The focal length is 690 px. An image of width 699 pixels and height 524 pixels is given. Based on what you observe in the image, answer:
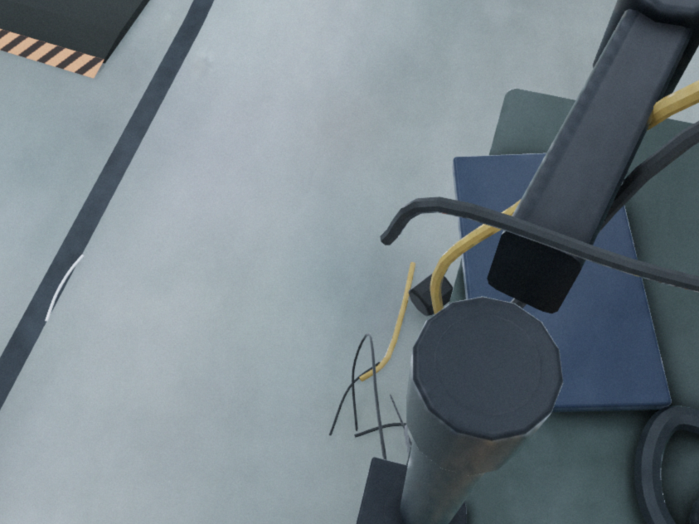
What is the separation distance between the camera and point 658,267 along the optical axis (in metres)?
0.257

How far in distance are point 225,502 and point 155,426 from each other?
0.259m

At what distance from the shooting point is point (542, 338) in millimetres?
257

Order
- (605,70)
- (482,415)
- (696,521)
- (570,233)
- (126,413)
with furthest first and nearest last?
1. (126,413)
2. (696,521)
3. (605,70)
4. (570,233)
5. (482,415)

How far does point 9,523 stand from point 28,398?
0.300 metres

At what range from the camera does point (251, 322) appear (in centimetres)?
180.0

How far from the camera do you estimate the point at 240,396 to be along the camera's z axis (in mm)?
1708

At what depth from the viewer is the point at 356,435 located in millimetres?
1645

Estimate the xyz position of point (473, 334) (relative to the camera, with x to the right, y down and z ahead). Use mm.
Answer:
(47, 27, 258)

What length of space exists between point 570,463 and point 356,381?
1.125 metres

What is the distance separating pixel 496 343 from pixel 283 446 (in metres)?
1.466

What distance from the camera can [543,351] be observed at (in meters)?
0.254

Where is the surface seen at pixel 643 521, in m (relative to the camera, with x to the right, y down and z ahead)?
(0.249, 0.220, 0.586)

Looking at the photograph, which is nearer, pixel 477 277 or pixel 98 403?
pixel 477 277

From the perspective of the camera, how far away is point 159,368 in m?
1.750

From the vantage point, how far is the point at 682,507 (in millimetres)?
590

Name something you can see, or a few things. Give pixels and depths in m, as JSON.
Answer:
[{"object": "dark grey cord", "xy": [450, 205], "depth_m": 0.252}]

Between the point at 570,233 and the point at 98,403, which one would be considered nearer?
the point at 570,233
